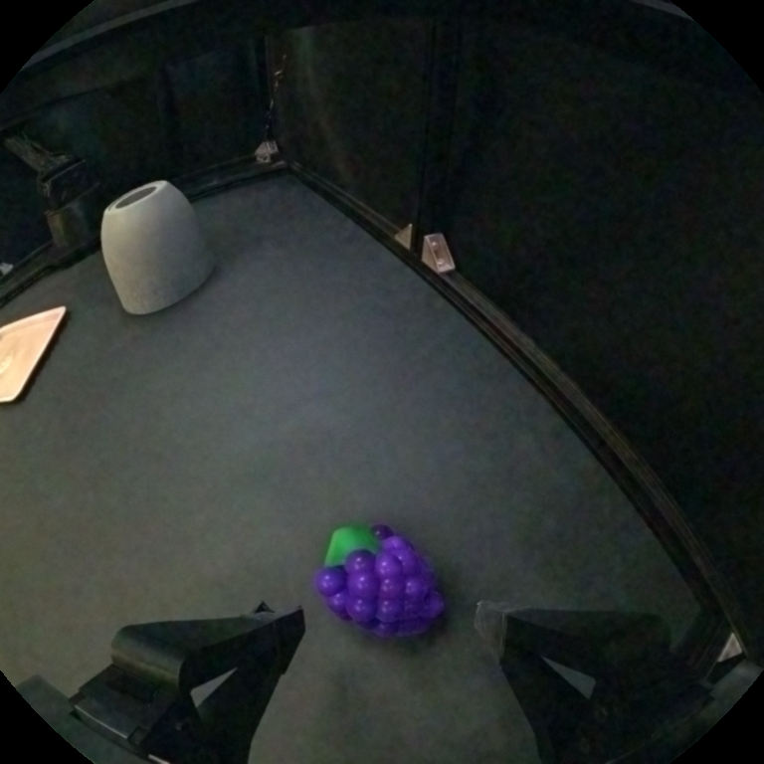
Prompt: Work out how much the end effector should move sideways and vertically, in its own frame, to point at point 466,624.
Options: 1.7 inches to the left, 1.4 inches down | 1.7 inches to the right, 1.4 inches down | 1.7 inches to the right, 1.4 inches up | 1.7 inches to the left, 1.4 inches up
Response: 1.7 inches to the right, 1.4 inches down

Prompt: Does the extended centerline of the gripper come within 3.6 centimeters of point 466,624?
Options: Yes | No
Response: No

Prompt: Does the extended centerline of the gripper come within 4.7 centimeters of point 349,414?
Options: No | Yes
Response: No

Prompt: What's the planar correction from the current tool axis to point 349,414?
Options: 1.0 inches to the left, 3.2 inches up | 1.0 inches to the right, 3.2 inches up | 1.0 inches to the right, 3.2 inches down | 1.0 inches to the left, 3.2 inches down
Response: 1.0 inches to the left, 3.2 inches up

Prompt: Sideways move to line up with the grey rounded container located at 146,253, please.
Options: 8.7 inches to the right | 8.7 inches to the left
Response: 8.7 inches to the left

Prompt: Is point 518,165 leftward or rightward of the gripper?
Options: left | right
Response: right

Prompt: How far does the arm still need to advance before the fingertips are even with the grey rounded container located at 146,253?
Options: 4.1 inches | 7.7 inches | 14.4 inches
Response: 4.1 inches

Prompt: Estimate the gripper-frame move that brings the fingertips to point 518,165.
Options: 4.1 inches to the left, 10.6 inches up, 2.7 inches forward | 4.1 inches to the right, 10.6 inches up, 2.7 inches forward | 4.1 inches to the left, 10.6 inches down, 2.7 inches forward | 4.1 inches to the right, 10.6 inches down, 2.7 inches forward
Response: 4.1 inches to the right, 10.6 inches up, 2.7 inches forward

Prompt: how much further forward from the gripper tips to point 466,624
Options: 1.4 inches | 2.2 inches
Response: 1.4 inches

